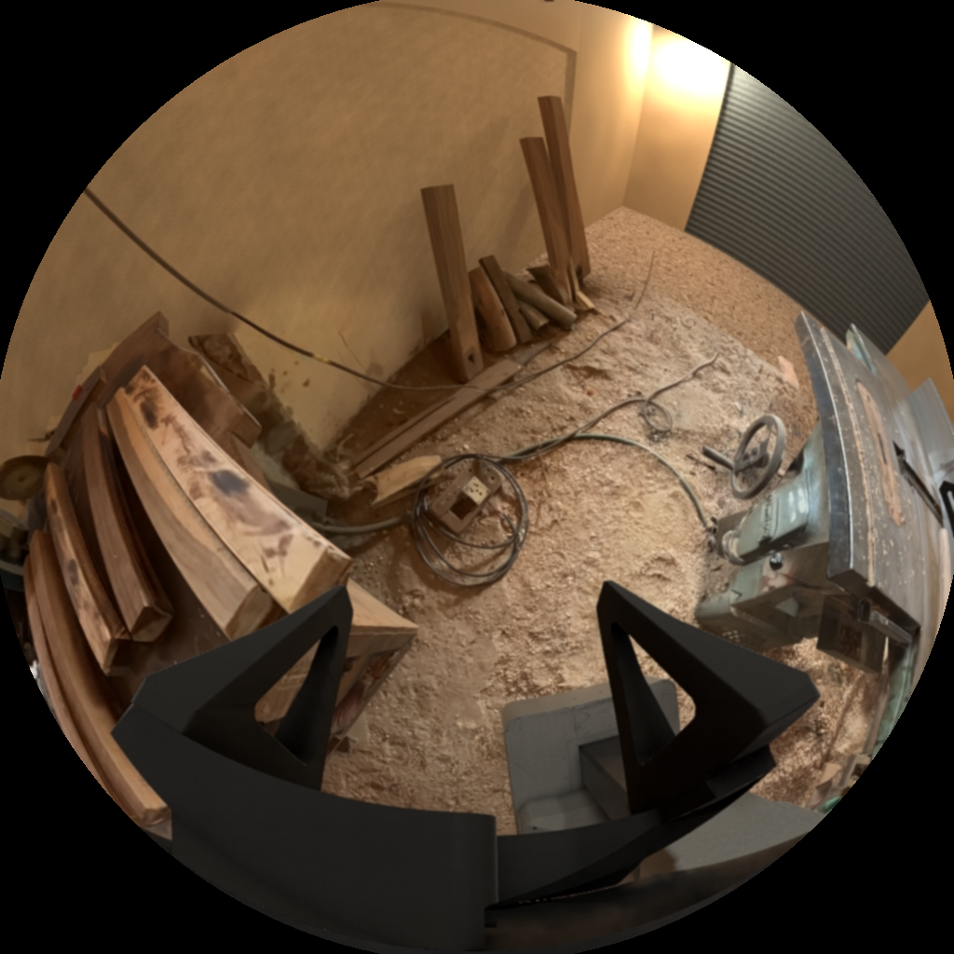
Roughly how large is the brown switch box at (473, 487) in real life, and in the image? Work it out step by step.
Real size ~ 27.5 cm
Opposite edges: (441, 524), (492, 467)
Size in the image = sqrt((492 - 441)**2 + (524 - 467)**2) = 76 px
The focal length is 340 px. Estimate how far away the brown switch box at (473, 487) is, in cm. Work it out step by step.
Distance from the camera = focal length * real size / size in the image = 340 * 27.5 / 76 = 123.0 cm
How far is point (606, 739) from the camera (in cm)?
64.9
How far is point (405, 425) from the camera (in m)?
1.335
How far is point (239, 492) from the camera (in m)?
0.200
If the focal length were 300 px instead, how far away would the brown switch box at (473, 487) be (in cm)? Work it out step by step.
Distance from the camera = focal length * real size / size in the image = 300 * 27.5 / 76 = 108.6 cm
